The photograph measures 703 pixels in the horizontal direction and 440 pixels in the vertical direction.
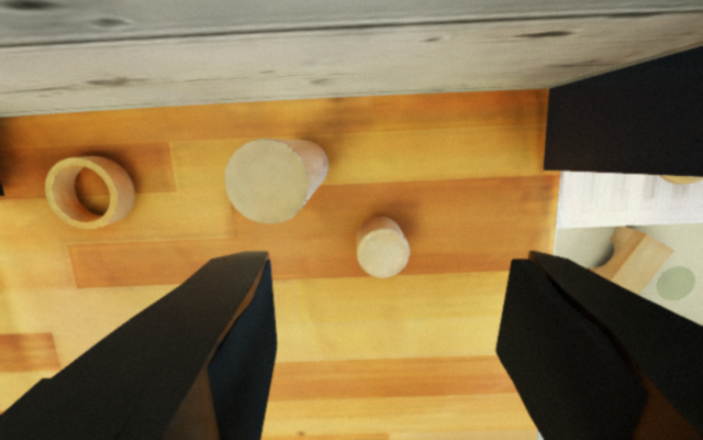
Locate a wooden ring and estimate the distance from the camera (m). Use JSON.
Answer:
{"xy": [59, 194], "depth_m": 0.196}

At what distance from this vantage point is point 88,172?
205 millimetres

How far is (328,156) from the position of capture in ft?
0.662

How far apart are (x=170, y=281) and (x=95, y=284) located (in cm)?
5.0

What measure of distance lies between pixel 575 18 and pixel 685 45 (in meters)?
0.062

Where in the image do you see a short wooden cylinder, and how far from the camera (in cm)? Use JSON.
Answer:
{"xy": [381, 232], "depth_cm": 18.1}

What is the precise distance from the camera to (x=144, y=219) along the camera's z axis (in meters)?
0.211

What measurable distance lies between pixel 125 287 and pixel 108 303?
17mm

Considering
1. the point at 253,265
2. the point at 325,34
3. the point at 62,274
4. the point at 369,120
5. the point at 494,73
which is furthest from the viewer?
the point at 62,274

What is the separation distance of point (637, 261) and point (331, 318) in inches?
10.08

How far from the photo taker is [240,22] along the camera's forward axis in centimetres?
7.1

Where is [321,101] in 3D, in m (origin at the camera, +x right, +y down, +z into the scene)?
(-0.017, -0.068, 0.195)

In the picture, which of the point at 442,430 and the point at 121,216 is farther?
the point at 442,430

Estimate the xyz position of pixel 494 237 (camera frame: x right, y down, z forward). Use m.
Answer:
(0.089, 0.011, 0.212)

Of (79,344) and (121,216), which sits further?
(79,344)

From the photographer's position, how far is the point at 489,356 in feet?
0.756

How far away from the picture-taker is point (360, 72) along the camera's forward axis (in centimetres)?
12.7

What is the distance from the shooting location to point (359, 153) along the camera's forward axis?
0.660ft

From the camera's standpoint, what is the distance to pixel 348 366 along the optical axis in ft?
0.764

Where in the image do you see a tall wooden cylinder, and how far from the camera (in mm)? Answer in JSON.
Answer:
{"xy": [274, 165], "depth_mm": 114}
